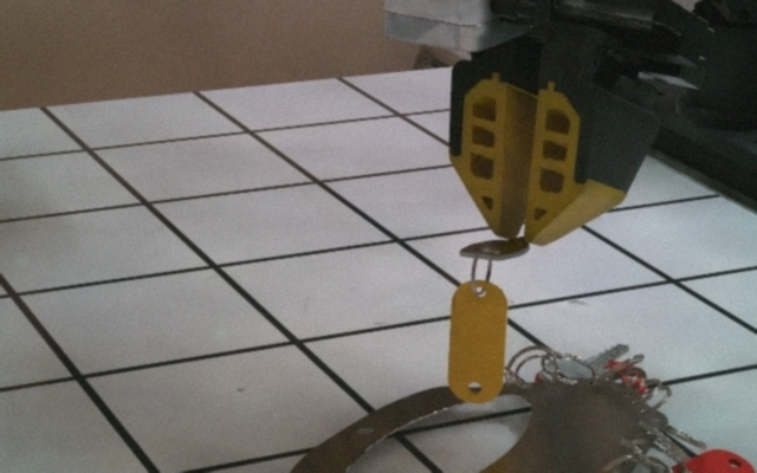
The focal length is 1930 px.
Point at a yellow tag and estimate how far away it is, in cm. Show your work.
Location: (474, 364)
Edges: (474, 403), (480, 280)
Size in the image = √((480 − 474)² + (403 − 280)²) = 123 px
True size ≈ 5.0 cm
Depth = focal length × true size ÷ size in the image = 1930 × 5.0 ÷ 123 = 78.5 cm
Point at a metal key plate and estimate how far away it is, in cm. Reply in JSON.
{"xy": [562, 412], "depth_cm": 76.5}
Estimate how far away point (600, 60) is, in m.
0.724
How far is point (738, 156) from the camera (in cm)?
106.8
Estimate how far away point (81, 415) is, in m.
0.781
